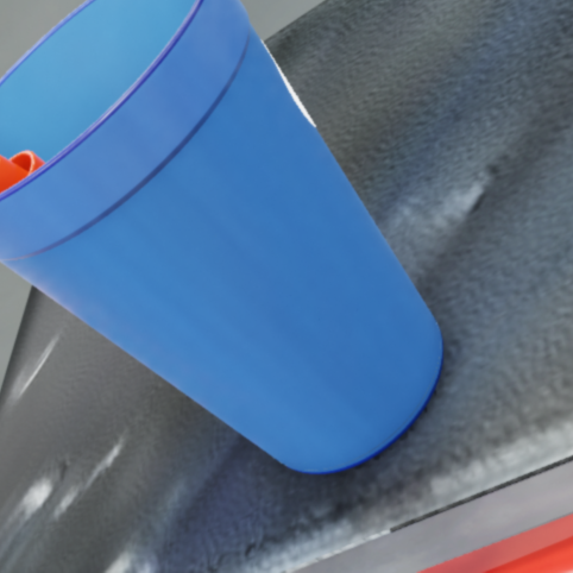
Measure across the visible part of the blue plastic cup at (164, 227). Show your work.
Physical span: about 13.6 cm
Opposite edges: (41, 39), (325, 474)
Span in pixels = sqrt((325 - 41)^2 + (474 - 39)^2) = 520 px
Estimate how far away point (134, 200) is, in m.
0.20
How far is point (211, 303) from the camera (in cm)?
21.6
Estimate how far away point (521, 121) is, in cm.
31.4
